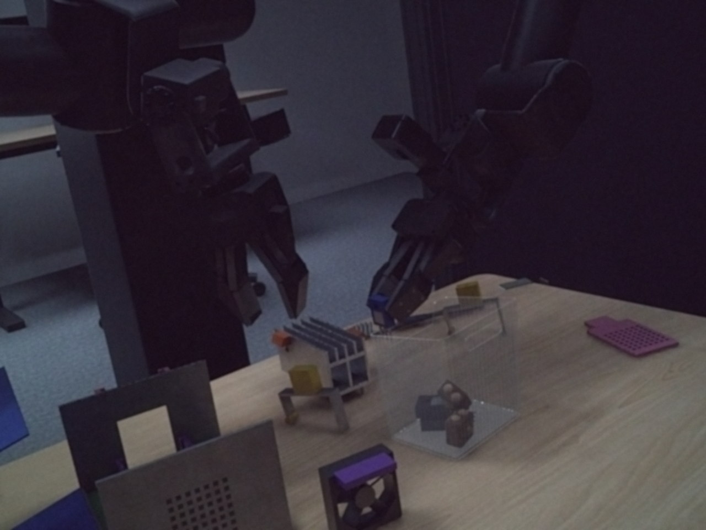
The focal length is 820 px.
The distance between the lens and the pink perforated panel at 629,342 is 883 mm.
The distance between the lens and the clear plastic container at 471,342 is 794 mm.
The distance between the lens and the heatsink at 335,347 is 830 mm.
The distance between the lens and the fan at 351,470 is 608 mm.
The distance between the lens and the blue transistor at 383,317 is 879 mm.
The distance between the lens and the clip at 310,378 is 787 mm.
